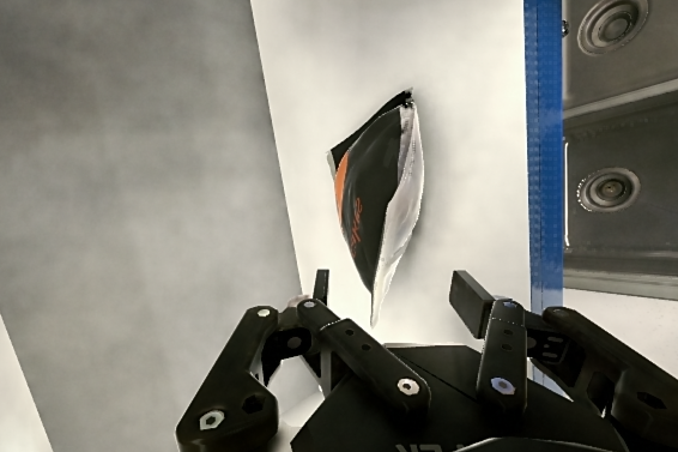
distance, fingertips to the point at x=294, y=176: 28 centimetres
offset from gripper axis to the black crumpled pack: Left 0 centimetres, up 4 centimetres
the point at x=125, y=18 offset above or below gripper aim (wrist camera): Up 21 centimetres
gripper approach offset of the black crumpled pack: 4 centimetres
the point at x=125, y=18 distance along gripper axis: 22 centimetres
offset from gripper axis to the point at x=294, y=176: Left 9 centimetres, up 4 centimetres
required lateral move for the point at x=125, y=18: Left
